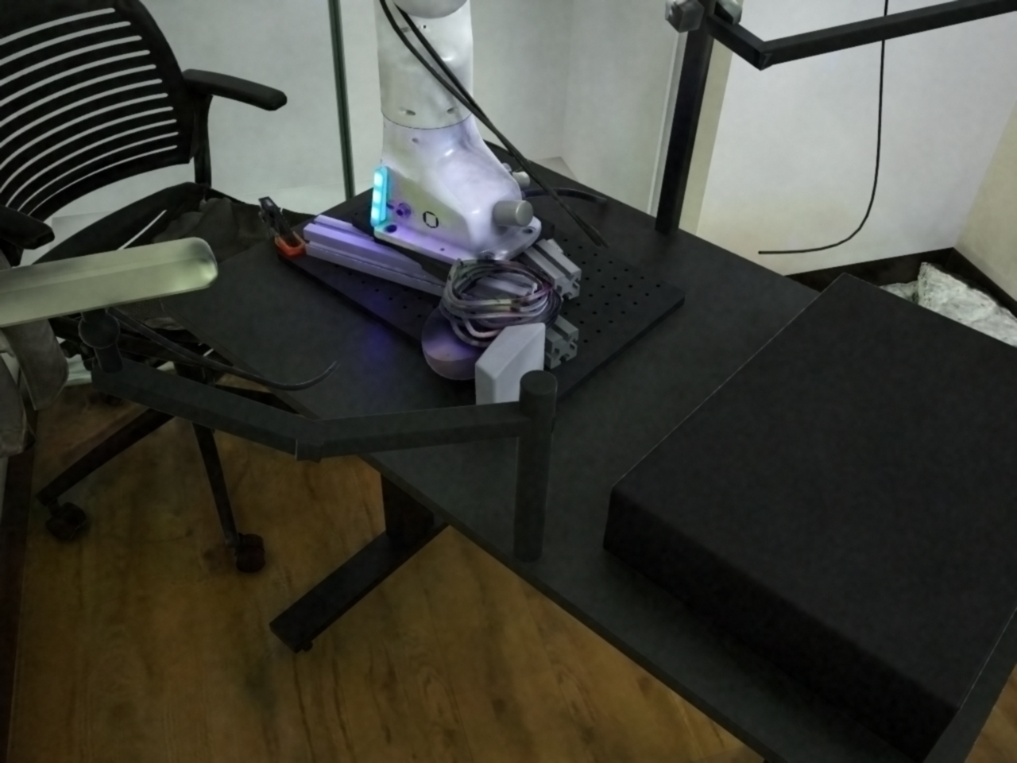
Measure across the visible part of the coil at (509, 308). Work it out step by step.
Physical size ≈ 12.8 cm
Opposite edges: (445, 288), (554, 322)
Size in pixels = sqrt((554 - 445)^2 + (322 - 288)^2) = 114 px
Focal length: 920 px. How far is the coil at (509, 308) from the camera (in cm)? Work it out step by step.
Depth = focal length * physical size / size in pixels = 920 * 12.8 / 114 = 103.3 cm
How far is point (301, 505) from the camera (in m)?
1.876
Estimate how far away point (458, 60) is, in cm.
103.7
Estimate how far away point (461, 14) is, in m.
1.048
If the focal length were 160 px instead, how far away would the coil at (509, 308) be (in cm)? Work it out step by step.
Depth = focal length * physical size / size in pixels = 160 * 12.8 / 114 = 18.0 cm
